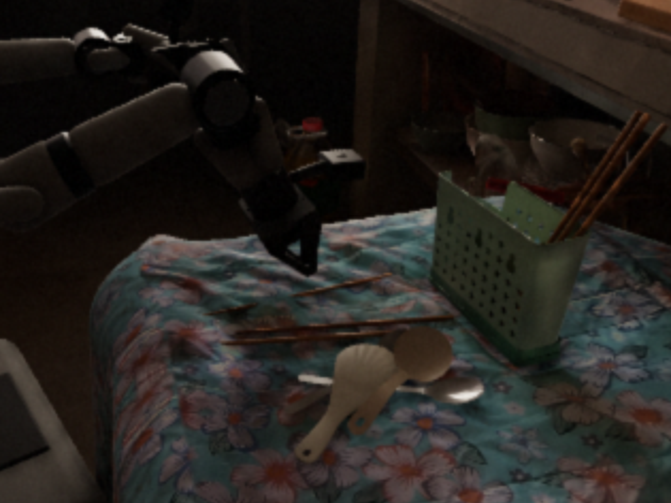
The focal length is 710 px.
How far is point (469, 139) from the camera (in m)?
1.457
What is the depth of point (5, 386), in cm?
108.5
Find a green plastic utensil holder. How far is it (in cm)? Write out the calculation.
Pixel: (499, 254)
Opposite edges: (481, 316), (520, 185)
Apparent size = sqrt((520 - 481)**2 + (316 - 185)**2) = 137 px
True size ~ 15.0 cm
Depth = focal length * true size / apparent size = 710 * 15.0 / 137 = 77.7 cm
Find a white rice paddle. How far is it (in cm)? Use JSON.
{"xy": [352, 386], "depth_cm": 70.0}
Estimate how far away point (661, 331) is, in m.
0.775
